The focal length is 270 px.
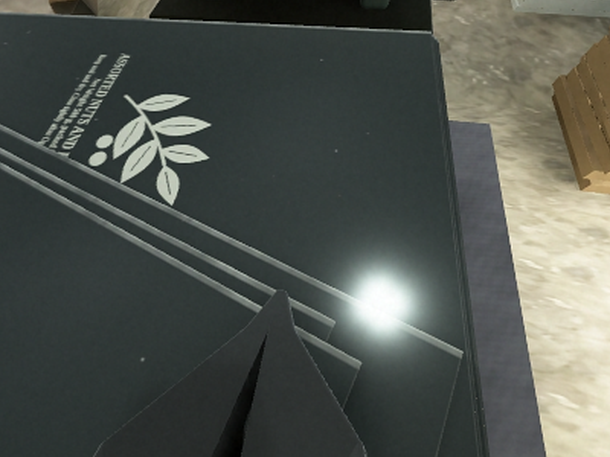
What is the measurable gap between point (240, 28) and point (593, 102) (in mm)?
1646

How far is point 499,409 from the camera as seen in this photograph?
19.5cm

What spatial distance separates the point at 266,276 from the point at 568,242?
4.657 ft

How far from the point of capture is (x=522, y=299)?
96.6 cm

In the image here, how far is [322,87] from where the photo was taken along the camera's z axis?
205 millimetres

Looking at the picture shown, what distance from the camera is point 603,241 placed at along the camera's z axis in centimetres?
104.3

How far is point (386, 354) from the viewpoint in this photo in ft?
0.407

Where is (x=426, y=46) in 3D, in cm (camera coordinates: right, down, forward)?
(10.2, -15.2, 22.1)

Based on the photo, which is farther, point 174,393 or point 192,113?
point 192,113

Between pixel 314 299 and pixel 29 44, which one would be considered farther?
pixel 29 44

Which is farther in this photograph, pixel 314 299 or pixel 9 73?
pixel 9 73

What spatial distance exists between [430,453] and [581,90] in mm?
1799

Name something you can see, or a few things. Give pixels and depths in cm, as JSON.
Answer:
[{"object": "dark cardboard sheet", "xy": [421, 380], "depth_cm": 11.9}]

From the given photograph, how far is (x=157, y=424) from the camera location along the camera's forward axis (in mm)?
47

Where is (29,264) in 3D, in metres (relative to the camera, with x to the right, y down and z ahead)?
(-0.149, 0.020, 0.150)

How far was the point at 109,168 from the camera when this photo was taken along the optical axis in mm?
181

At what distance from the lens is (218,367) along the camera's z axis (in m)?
0.062

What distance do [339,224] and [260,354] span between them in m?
0.098
